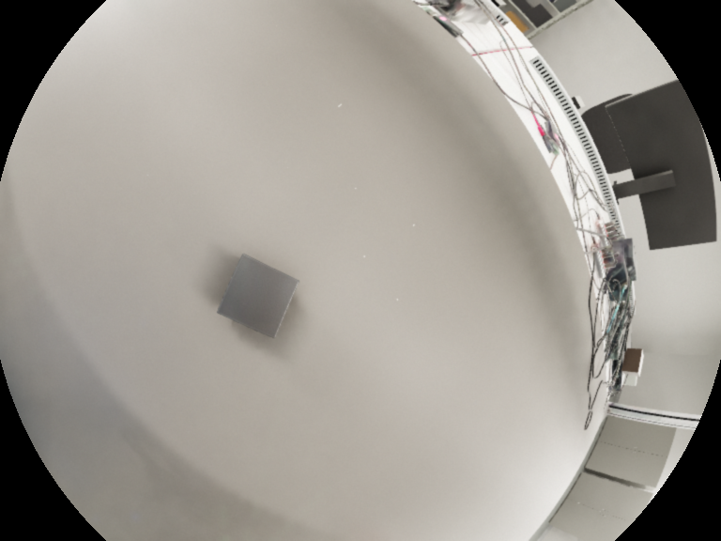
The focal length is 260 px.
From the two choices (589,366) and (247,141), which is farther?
(589,366)

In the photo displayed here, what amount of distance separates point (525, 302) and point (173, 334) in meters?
0.36

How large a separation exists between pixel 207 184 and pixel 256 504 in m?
0.26

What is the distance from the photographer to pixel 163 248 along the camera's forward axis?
0.446 ft

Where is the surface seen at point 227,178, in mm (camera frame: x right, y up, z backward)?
(-94, 64, -156)

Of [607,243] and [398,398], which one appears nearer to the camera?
[398,398]

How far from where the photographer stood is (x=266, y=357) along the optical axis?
0.16 metres

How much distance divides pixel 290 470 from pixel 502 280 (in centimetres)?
27.8

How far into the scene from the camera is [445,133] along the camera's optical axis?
23.9 cm

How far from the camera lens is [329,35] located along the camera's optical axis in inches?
7.66

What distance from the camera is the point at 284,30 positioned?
17.6 cm

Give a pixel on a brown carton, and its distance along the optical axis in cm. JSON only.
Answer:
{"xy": [629, 365], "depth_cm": 47.1}

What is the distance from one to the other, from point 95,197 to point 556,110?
0.89m

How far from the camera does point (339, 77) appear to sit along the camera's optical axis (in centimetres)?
19.5

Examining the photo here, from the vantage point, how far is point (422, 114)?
0.23 meters

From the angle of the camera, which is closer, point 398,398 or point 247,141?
point 247,141

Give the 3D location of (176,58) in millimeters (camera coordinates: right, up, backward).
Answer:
(-170, 196, -134)

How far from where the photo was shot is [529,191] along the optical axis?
0.30 m
